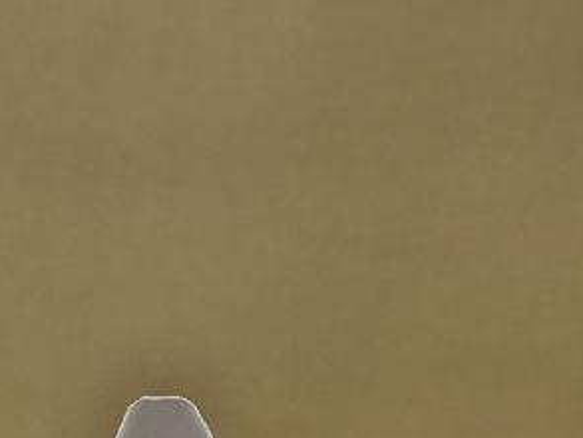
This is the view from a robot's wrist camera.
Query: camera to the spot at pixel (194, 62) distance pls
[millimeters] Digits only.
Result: 91
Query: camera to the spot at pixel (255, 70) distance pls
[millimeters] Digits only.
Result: 92
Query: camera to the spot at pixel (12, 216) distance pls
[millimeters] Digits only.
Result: 98
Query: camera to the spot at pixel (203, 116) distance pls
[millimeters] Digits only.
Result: 94
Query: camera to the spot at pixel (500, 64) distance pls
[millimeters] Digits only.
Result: 95
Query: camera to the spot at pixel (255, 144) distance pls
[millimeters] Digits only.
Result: 97
